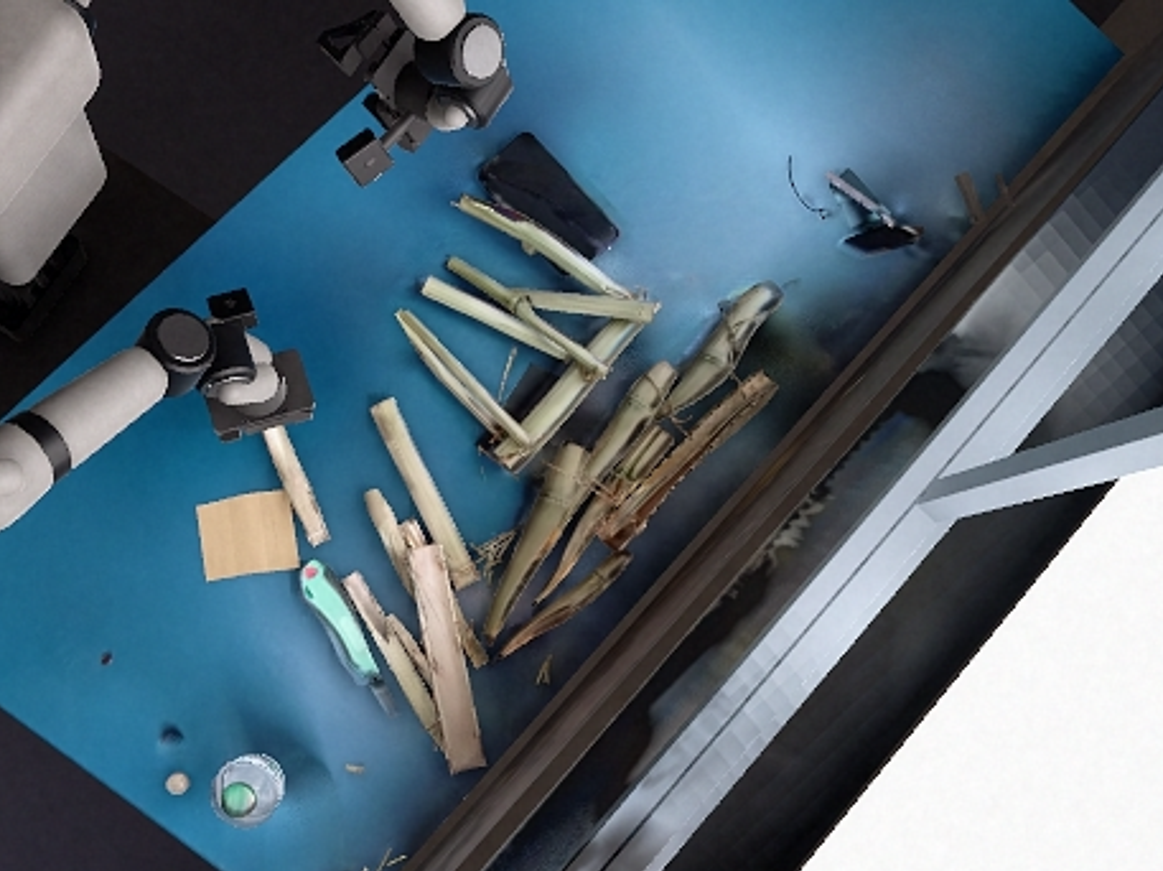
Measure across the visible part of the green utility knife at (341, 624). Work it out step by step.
Physical size ≈ 18.9 cm
Edges: (305, 565), (398, 715)
Apparent size = √((398 − 305)² + (715 − 565)²) = 176 px
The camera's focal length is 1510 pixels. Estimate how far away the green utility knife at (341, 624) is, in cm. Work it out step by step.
Distance = focal length × physical size ÷ apparent size = 1510 × 18.9 ÷ 176 = 162.2 cm
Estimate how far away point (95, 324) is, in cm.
216.4
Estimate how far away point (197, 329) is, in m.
1.33
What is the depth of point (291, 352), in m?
1.52
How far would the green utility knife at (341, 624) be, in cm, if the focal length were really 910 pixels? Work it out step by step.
Distance = focal length × physical size ÷ apparent size = 910 × 18.9 ÷ 176 = 97.7 cm
